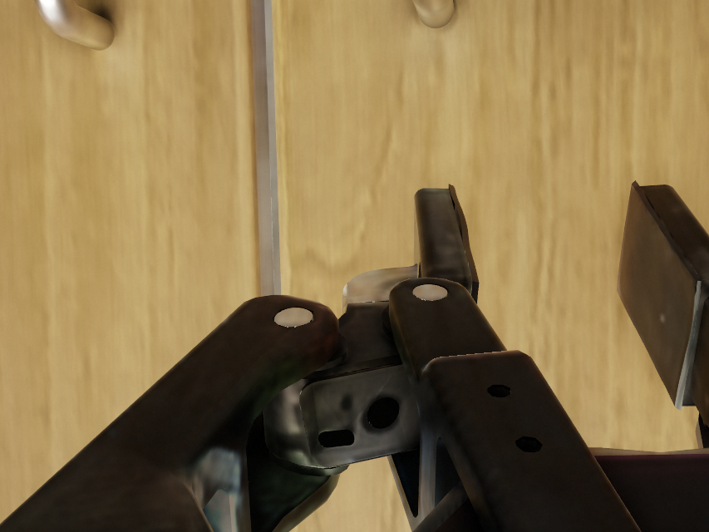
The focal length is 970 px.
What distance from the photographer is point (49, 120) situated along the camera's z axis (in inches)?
9.43

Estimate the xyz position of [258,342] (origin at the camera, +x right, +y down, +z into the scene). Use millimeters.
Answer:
(-12, 9, 118)

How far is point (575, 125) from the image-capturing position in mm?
212

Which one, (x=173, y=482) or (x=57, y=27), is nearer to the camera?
(x=173, y=482)

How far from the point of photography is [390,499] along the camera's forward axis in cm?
22.2

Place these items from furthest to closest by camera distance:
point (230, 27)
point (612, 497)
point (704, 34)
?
point (230, 27) > point (704, 34) > point (612, 497)

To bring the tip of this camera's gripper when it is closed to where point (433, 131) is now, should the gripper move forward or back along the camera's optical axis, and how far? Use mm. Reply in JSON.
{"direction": "forward", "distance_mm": 41}

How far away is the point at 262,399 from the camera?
0.111m

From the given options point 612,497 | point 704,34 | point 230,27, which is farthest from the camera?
point 230,27

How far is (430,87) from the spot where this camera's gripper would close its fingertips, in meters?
0.056

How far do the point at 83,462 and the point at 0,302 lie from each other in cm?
16.0

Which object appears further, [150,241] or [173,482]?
[150,241]

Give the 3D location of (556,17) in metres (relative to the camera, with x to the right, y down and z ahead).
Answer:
(0.044, -0.054, 0.211)

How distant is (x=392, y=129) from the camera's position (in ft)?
0.711

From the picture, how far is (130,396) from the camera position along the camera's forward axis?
24.1 cm

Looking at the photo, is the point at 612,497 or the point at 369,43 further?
the point at 369,43

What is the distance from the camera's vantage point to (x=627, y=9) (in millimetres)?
209

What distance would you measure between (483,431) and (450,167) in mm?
127

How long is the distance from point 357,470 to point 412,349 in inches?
4.46

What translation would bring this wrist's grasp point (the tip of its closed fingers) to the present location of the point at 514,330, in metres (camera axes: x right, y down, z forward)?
(0.003, 0.020, 0.042)

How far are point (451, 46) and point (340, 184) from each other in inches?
1.54

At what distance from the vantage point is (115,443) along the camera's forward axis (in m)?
0.100

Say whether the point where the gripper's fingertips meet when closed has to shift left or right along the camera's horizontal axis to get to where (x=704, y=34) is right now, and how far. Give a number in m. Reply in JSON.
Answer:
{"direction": "right", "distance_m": 0.042}

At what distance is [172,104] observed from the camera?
235 millimetres

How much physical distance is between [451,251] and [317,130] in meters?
0.083

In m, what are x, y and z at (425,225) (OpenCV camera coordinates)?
(0.011, -0.006, 0.153)

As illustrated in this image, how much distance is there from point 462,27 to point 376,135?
30 millimetres
